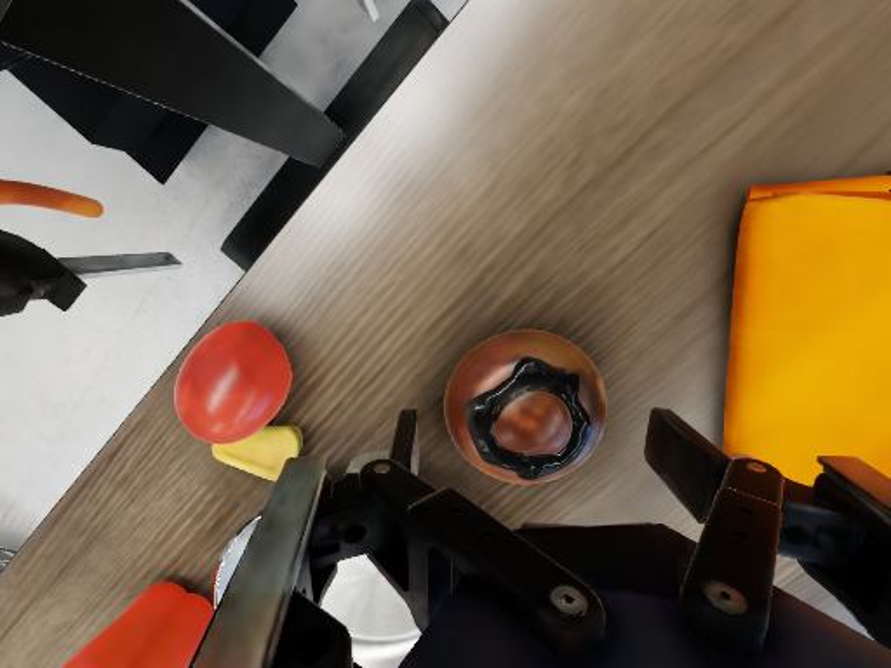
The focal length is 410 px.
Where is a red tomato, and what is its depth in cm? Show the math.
Location: (230, 397)
Opposite edges: (195, 347), (269, 421)
Size in the image = √((269 - 195)² + (421 - 347)²) = 105 px
Real size ≈ 3.8 cm
Depth = focal length · real size / size in the image = 410 · 3.8 / 105 = 14.8 cm
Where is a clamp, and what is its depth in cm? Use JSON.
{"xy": [21, 270], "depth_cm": 23.1}
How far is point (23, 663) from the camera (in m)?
0.227
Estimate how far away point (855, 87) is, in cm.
14.8
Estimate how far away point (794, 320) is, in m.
0.155
